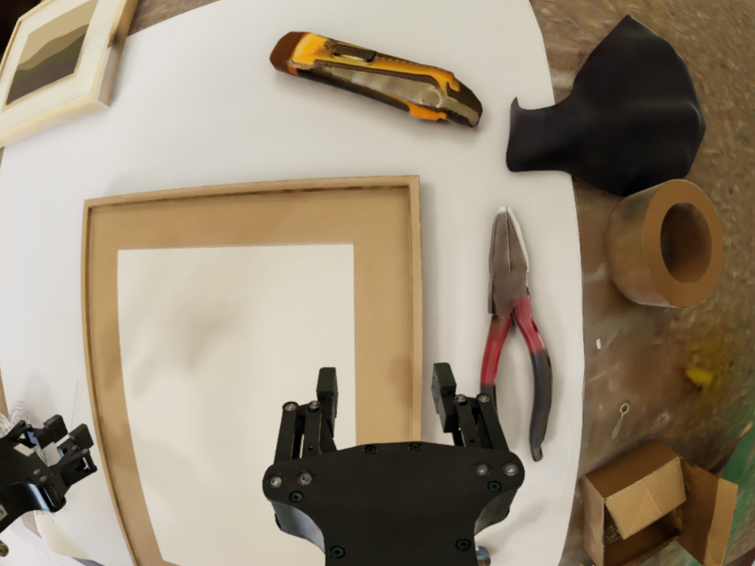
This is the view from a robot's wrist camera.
- How much space is there between your fingertips and the brown tape roll at (694, 238)?
- 0.241 m
- How much space is there between your fingertips and the black cloth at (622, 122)?
- 0.245 m
- How much space is there between your fingertips and the red black pliers at (505, 275)?
- 0.105 m
